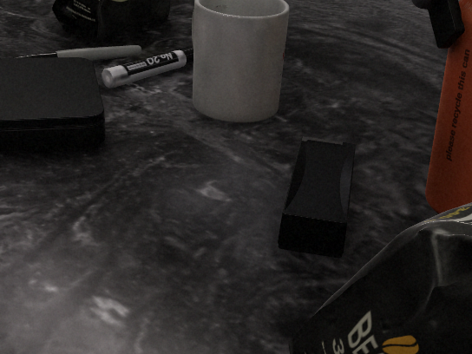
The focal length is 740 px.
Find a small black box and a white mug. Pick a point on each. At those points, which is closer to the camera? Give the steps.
Small black box: pixel (315, 167), depth ≈ 54.1 cm
White mug: pixel (254, 37), depth ≈ 61.3 cm
Comparison: 54.1 < 61.3
Answer: small black box
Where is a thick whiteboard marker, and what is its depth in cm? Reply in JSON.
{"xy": [118, 75], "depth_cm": 68.8}
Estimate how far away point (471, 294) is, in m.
0.264
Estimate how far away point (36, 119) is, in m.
0.564
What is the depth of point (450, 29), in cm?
44.4
